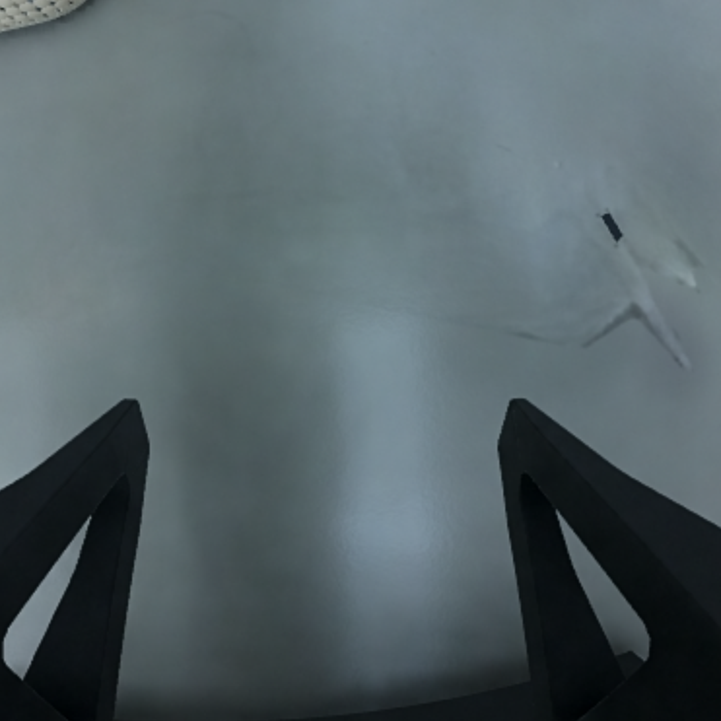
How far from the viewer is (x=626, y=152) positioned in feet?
1.337

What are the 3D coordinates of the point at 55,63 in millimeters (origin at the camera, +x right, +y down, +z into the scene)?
(-239, -228, 375)

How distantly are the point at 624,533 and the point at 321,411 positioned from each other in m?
0.325

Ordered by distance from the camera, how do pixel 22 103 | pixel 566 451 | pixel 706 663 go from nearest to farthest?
1. pixel 706 663
2. pixel 566 451
3. pixel 22 103

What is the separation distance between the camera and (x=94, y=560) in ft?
0.309

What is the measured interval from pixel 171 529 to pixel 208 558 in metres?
0.032

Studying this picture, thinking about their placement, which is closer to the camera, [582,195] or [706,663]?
[706,663]

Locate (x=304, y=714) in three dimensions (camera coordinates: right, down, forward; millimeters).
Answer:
(-37, 266, 386)

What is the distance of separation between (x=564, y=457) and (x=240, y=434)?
319mm

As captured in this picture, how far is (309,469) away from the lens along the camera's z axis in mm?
388

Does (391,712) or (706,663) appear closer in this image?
(706,663)

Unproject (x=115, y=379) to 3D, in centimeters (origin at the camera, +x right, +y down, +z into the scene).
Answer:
(-16.6, 1.6, 37.8)

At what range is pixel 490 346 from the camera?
0.397 metres

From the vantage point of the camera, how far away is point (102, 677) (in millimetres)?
85

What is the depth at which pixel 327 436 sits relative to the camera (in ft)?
1.275

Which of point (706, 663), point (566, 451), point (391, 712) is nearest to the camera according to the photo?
point (706, 663)

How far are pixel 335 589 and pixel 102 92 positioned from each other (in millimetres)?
400

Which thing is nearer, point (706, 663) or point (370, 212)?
point (706, 663)

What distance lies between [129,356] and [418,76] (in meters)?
0.289

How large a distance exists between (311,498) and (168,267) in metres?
0.184

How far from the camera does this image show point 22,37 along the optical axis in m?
0.372

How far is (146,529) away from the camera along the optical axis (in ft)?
1.244

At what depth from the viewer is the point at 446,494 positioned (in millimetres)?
394
